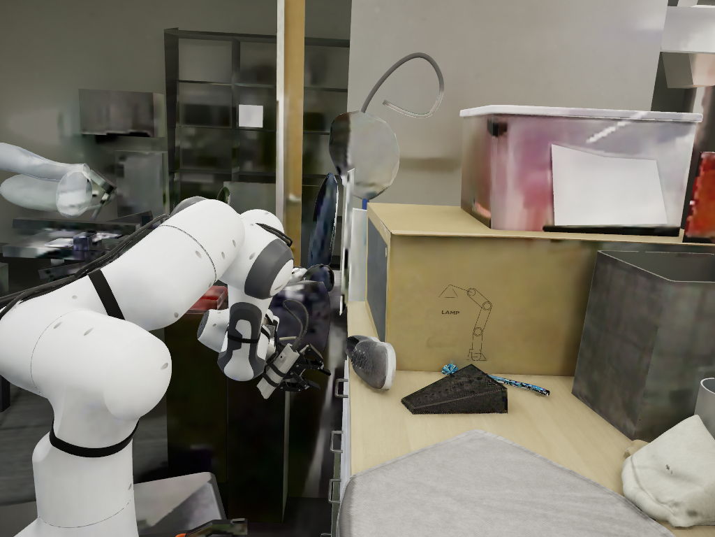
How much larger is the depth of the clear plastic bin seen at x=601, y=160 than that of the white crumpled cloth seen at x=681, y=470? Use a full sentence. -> The difference in camera distance, the clear plastic bin seen at x=601, y=160 minus the white crumpled cloth seen at x=681, y=470, is 40.4 centimeters.
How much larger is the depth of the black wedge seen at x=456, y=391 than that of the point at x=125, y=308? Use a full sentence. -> The difference in camera distance, the black wedge seen at x=456, y=391 minus the point at x=125, y=308, is 45.5 centimeters.
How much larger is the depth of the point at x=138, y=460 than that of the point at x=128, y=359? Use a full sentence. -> The difference in camera distance, the point at x=138, y=460 minus the point at x=128, y=359, is 193.9 centimeters.
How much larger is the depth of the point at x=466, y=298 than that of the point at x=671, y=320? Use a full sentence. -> The difference in camera distance, the point at x=466, y=298 minus the point at x=671, y=320, is 26.8 centimeters.
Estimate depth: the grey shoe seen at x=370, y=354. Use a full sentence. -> The estimated depth of the grey shoe seen at x=370, y=354 from the camera is 124.9 centimeters.
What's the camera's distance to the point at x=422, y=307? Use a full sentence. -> From the look of it, the point at x=422, y=307 is 131.4 centimeters from the camera.
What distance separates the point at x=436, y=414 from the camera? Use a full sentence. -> From the lens, the point at x=436, y=414 is about 115.9 centimeters away.
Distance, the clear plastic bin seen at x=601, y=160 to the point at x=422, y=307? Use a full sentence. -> The Euclidean distance from the clear plastic bin seen at x=601, y=160 to the point at x=422, y=307 measures 51.5 centimeters.
